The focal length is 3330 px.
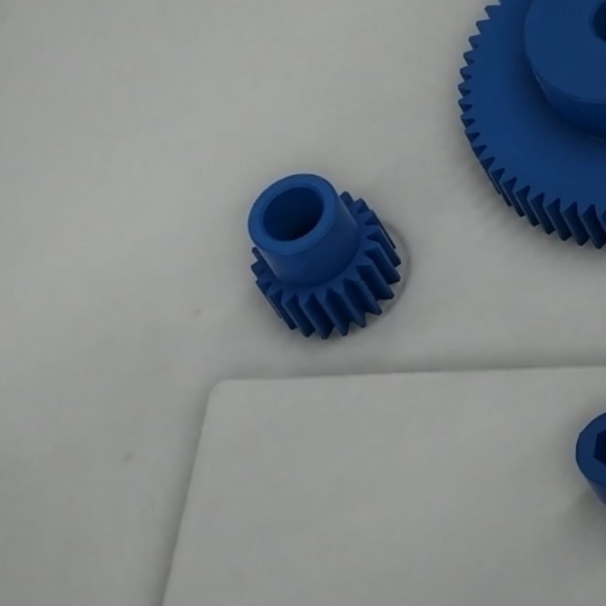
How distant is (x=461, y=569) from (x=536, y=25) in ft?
0.311

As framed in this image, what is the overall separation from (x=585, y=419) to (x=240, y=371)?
7.1 centimetres

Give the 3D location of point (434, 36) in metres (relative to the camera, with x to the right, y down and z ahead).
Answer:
(0.023, -0.046, 0.568)

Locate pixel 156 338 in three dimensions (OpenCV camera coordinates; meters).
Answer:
(-0.024, 0.006, 0.555)

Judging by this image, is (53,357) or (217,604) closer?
(217,604)

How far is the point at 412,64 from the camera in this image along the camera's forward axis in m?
0.567

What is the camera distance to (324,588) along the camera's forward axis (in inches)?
19.64

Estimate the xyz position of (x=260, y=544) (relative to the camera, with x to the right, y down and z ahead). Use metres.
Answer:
(-0.006, 0.037, 0.508)

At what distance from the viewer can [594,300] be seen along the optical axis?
0.526 m

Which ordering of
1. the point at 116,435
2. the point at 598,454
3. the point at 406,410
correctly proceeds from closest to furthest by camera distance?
the point at 598,454
the point at 406,410
the point at 116,435

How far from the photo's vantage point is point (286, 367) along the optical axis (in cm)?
54.2

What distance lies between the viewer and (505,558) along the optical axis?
490mm

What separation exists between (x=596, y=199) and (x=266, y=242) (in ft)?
0.173

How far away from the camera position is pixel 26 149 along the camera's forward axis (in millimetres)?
590

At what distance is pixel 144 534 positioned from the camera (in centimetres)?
53.4

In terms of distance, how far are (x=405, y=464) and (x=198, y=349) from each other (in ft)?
0.191

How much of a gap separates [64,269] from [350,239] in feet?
0.202

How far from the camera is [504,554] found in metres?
0.490

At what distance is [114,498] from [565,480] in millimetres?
84

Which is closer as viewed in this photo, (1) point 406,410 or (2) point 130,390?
(1) point 406,410

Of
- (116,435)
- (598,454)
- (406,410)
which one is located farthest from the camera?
(116,435)

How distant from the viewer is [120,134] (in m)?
0.583

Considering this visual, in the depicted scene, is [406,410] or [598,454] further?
[406,410]
